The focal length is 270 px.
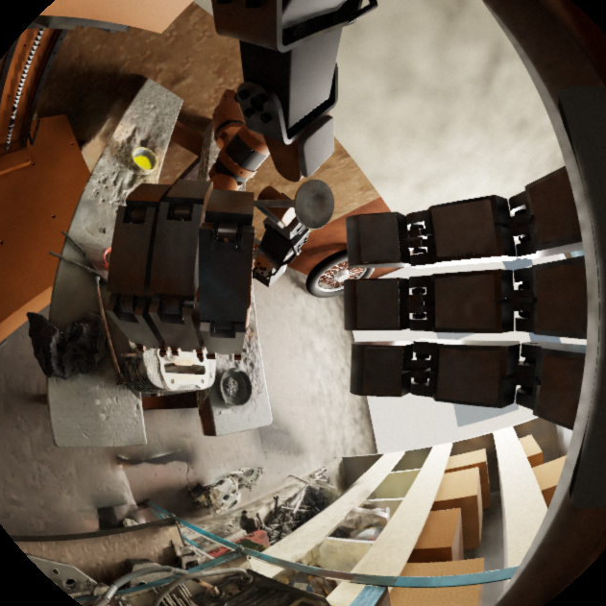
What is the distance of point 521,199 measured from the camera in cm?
9.2

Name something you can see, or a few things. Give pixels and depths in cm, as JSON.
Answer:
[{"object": "engine valve", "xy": [306, 206], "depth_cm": 13.2}, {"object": "dark cloth rag", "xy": [56, 348], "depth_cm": 27.7}, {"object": "small round container", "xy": [145, 164], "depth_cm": 52.2}, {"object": "grey curved tube", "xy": [232, 570], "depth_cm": 32.4}]

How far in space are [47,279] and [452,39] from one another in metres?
1.52

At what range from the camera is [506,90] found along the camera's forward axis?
0.69m

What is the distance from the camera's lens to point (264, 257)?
11.34 inches

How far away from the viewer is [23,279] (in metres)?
0.42

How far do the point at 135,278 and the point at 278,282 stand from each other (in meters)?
1.76

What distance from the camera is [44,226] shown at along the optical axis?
48.6 centimetres

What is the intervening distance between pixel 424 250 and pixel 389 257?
0.94 inches

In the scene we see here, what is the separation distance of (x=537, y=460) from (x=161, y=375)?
1.44 m

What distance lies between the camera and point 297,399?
1.65 m

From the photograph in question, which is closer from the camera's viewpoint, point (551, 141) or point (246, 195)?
point (246, 195)

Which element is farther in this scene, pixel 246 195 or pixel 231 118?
pixel 231 118

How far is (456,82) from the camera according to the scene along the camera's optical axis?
71.1 centimetres

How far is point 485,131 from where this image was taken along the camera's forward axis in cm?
95.4

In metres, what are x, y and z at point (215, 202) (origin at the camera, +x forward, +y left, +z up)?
(0.149, 0.053, 0.060)

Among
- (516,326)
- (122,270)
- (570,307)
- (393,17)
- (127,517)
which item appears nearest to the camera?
(570,307)

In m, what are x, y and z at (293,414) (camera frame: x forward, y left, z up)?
(1.572, 0.063, -0.692)
